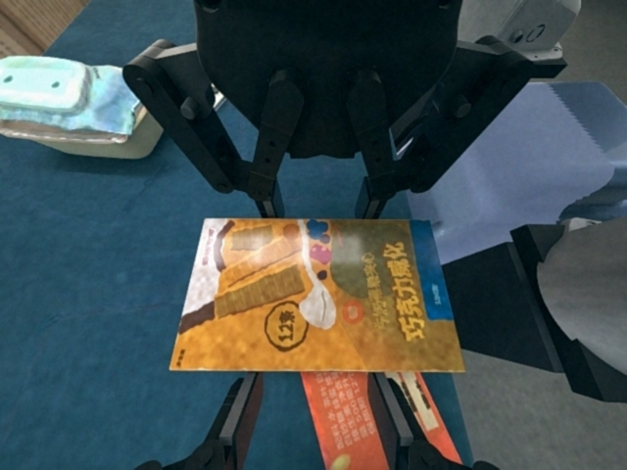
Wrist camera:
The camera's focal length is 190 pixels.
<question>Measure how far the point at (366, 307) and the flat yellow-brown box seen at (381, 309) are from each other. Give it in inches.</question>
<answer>Approx. 0.3 inches.</answer>
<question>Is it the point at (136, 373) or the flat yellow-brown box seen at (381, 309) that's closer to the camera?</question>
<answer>The flat yellow-brown box seen at (381, 309).</answer>
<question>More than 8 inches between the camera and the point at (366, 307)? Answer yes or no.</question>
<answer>No.</answer>
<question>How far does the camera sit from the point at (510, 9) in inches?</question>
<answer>Approx. 11.6 inches.</answer>
